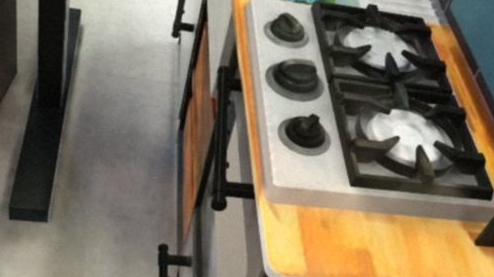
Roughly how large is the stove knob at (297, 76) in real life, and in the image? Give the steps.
Physical size ≈ 4.5 cm
Endpoints: (274, 76), (317, 76)
Size in pixels = 317 - 274 = 43 px
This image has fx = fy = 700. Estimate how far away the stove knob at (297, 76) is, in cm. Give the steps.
Distance = focal length * physical size / size in pixels = 700 * 4.5 / 43 = 73.3 cm
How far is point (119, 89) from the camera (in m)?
1.51
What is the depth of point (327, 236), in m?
0.58
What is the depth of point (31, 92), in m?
1.44
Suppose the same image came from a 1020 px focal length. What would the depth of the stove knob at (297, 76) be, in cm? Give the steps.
Distance = focal length * physical size / size in pixels = 1020 * 4.5 / 43 = 106.7 cm
